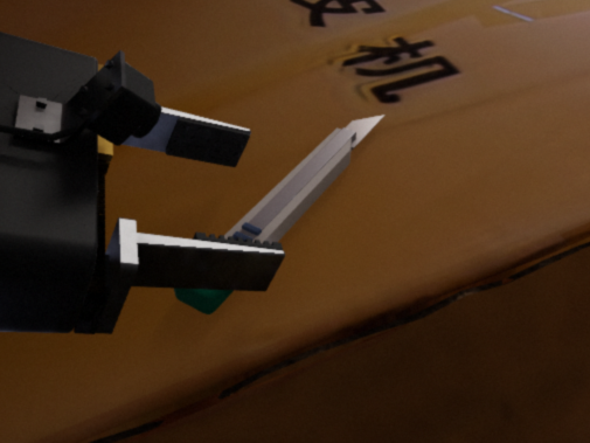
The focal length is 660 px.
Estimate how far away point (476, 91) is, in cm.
43.9
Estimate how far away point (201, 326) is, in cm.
29.0
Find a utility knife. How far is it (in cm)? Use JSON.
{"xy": [286, 200], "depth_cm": 33.7}
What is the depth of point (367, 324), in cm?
29.4
